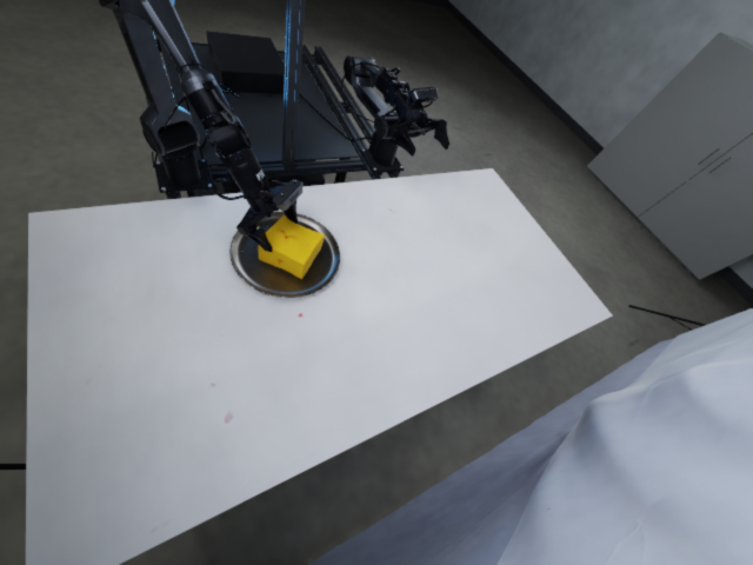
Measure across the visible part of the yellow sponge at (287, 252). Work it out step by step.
True size: about 11.5 cm
Edge pixels: (280, 268), (300, 225)
Size in the image = sqrt((300 - 280)^2 + (268 - 225)^2) = 47 px
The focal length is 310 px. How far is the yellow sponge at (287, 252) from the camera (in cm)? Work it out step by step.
Distance from the camera = focal length * true size / size in the image = 310 * 11.5 / 47 = 75.9 cm
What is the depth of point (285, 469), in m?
0.561
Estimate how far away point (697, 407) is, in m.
0.646
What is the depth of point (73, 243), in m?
0.668
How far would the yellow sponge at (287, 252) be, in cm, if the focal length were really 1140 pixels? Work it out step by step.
Distance from the camera = focal length * true size / size in the image = 1140 * 11.5 / 47 = 278.9 cm
